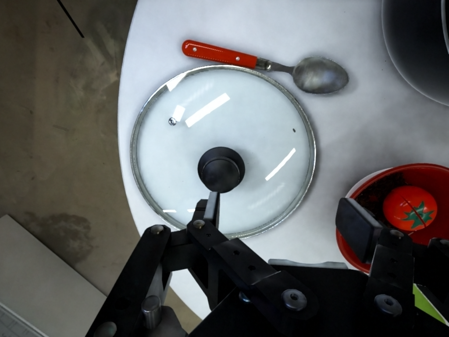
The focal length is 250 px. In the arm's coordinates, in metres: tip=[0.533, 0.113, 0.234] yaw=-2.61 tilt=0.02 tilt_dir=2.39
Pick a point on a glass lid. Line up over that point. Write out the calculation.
Glass lid: pixel (201, 124)
Going straight down, the gripper lands at: (257, 144)
Gap right in the picture ~ -0.068 m
Gap up in the picture ~ 0.022 m
Picture right, in the arm's axes = (cos(yaw), sin(yaw)) = (cos(-2.61), sin(-2.61)) = (-0.862, -0.507)
Picture up, in the arm's axes = (-sin(yaw), cos(yaw)) = (0.507, -0.862)
Move = gap right * picture right + gap up * picture up = -0.068 * (-0.862, -0.507) + 0.022 * (0.507, -0.862) = (0.070, 0.016) m
Target = tip + move = (0.533, 0.113) + (0.070, 0.016) = (0.603, 0.129) m
Length of the move = sqrt(0.070**2 + 0.016**2) = 0.072 m
Lined up before the move (within 0.02 m)? 0.072 >= 0.02, so no
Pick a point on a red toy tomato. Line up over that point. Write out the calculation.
Red toy tomato: pixel (397, 211)
Going straight down, the gripper lands at: (257, 144)
Gap right in the picture ~ 0.180 m
Gap up in the picture ~ -0.076 m
Picture right, in the arm's axes = (cos(yaw), sin(yaw)) = (cos(-2.61), sin(-2.61)) = (-0.862, -0.507)
Picture up, in the arm's axes = (-sin(yaw), cos(yaw)) = (0.507, -0.862)
Move = gap right * picture right + gap up * picture up = 0.180 * (-0.862, -0.507) + (-0.076) * (0.507, -0.862) = (-0.194, -0.026) m
Target = tip + move = (0.533, 0.113) + (-0.194, -0.026) = (0.339, 0.087) m
Length of the move = sqrt((-0.194)**2 + (-0.026)**2) = 0.196 m
Lined up before the move (within 0.02 m)? 0.196 >= 0.02, so no
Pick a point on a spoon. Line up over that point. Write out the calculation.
Spoon: pixel (331, 78)
Going straight down, the gripper lands at: (257, 144)
Gap right in the picture ~ 0.081 m
Gap up in the picture ~ 0.079 m
Picture right, in the arm's axes = (cos(yaw), sin(yaw)) = (cos(-2.61), sin(-2.61)) = (-0.862, -0.507)
Picture up, in the arm's axes = (-sin(yaw), cos(yaw)) = (0.507, -0.862)
Move = gap right * picture right + gap up * picture up = 0.081 * (-0.862, -0.507) + 0.079 * (0.507, -0.862) = (-0.030, -0.109) m
Target = tip + move = (0.533, 0.113) + (-0.030, -0.109) = (0.503, 0.004) m
Length of the move = sqrt((-0.030)**2 + (-0.109)**2) = 0.113 m
Lined up before the move (within 0.02 m)? 0.113 >= 0.02, so no
